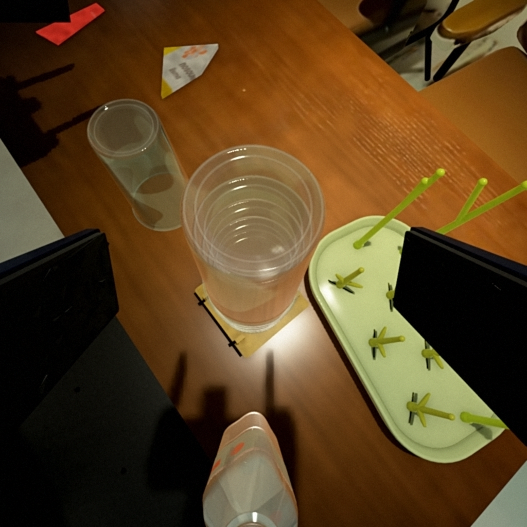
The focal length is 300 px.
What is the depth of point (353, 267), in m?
0.39
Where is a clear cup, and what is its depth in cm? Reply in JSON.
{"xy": [157, 186], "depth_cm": 32.9}
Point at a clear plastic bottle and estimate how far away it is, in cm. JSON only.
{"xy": [246, 483], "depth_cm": 18.4}
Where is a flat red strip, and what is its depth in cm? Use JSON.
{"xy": [64, 29], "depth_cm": 50.8}
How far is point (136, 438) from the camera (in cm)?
56.4
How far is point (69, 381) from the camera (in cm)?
58.6
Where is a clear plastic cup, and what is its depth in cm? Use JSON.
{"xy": [238, 230], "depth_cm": 13.9}
